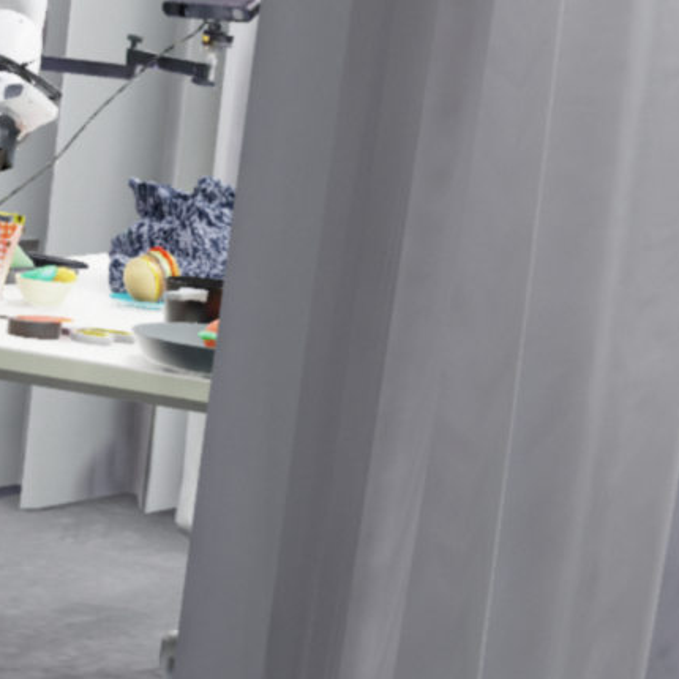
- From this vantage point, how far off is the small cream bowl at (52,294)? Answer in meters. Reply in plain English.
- Judging by eye, the small cream bowl at (52,294) is 4.23m from the camera.
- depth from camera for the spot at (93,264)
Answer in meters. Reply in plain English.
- The estimated depth of the spot at (93,264) from the camera is 4.92m.
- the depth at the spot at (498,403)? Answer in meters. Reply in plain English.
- The z-distance from the camera to the spot at (498,403) is 2.58m.
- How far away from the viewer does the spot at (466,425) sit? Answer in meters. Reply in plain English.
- From the viewpoint of this photo, the spot at (466,425) is 2.56m away.
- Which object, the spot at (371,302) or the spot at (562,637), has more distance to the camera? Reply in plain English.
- Depth comparison of the spot at (371,302) and the spot at (562,637): the farther is the spot at (562,637).
